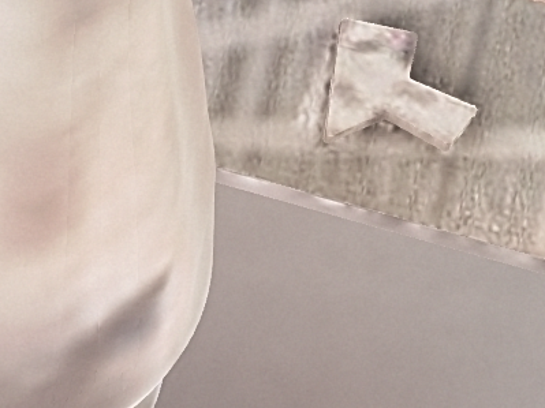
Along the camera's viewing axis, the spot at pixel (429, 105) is 120 cm out.
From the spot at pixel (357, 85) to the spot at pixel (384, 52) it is 1 cm.
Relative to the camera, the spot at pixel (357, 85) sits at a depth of 120 cm.
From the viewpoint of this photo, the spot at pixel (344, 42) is 120 cm away.
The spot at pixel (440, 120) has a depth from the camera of 120 cm.
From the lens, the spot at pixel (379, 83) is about 120 cm away.
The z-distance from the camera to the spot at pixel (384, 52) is 121 cm.
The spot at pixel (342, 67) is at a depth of 120 cm.
